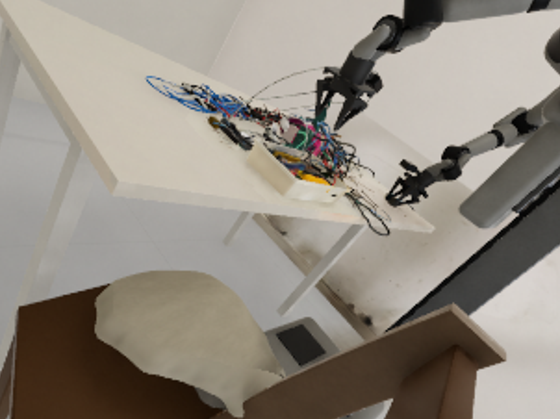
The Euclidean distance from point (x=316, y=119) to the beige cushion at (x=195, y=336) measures 739 millimeters.
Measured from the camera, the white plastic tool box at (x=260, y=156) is 839 millimeters away.
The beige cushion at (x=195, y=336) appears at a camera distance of 601 millimeters.
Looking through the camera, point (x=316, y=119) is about 1126 millimeters away.
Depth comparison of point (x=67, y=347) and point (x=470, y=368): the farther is point (x=67, y=347).
